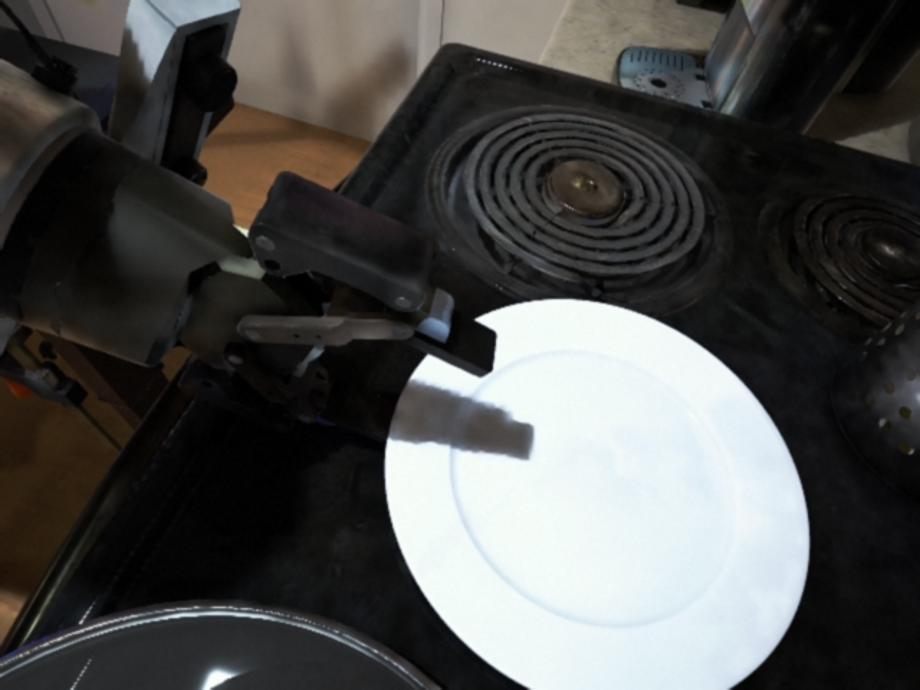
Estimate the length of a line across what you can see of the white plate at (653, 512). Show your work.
Physical span ≈ 22.1 cm
Edges: (387, 494), (803, 494)
Span in pixels = 803 - 387 = 416 px
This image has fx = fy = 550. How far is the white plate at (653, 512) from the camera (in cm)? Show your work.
Distance = focal length · physical span / span in pixels = 550 · 22.1 / 416 = 29.2 cm
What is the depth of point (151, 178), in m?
0.194
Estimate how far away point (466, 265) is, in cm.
38.7
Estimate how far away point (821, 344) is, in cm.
38.2
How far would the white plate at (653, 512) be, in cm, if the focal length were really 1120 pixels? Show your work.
Distance = focal length · physical span / span in pixels = 1120 · 22.1 / 416 = 59.5 cm
